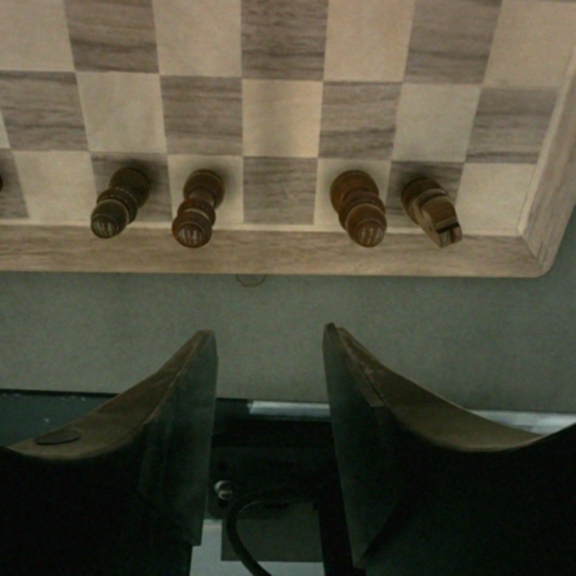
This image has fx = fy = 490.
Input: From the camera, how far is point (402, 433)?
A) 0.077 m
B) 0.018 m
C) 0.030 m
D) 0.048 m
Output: A) 0.077 m
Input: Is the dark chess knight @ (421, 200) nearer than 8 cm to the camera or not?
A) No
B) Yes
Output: A) No
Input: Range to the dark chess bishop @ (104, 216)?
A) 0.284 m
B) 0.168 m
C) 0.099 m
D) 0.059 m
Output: B) 0.168 m
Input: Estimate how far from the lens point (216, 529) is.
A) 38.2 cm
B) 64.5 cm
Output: A) 38.2 cm
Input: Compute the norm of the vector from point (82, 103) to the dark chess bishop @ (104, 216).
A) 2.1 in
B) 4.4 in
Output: A) 2.1 in
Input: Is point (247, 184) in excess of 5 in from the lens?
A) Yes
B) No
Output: A) Yes
